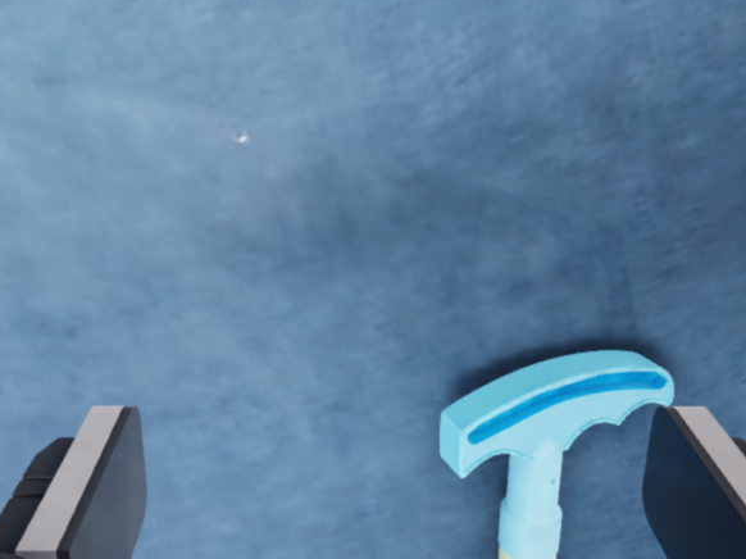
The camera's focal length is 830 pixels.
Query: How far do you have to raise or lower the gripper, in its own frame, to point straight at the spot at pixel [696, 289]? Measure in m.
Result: In gripper coordinates, the vertical correction needed to align with the spot at pixel [696, 289] is 0.020 m down.
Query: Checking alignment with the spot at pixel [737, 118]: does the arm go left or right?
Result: I'd say right.
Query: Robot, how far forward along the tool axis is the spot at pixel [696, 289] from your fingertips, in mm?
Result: 113 mm from the fingertips.
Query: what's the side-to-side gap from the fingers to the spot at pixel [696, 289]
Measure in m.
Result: 0.102 m right to line up with the spot at pixel [696, 289].
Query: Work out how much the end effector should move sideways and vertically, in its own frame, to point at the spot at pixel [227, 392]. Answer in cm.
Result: Aligning the claw with the spot at pixel [227, 392] in the end effector's frame takes 4.2 cm left and 4.1 cm down.
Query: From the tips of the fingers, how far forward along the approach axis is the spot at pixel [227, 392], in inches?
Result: About 3.4 in along the axis.
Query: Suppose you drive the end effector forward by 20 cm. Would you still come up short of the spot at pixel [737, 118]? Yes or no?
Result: No.
